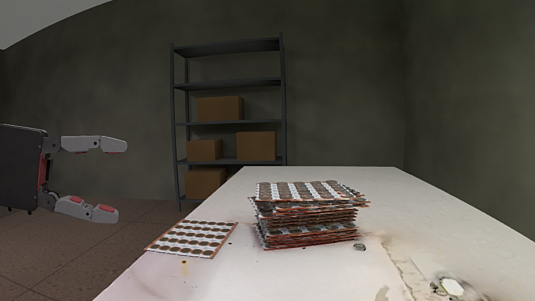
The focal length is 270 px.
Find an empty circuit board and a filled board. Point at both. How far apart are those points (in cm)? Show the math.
Empty circuit board: pixel (195, 241), depth ≈ 43.6 cm
Filled board: pixel (324, 190), depth ≈ 42.5 cm
Gap in the image plane ≈ 22.4 cm
Depth gap = 43.6 - 42.5 = 1.1 cm
Straight-line distance = √(gap in the image plane² + depth gap²) = √(22.4² + 1.1²) = 22.4 cm
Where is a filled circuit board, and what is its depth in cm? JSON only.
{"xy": [300, 230], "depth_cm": 41.2}
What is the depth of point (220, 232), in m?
0.473
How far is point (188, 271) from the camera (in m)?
0.345
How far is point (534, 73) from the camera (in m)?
0.846
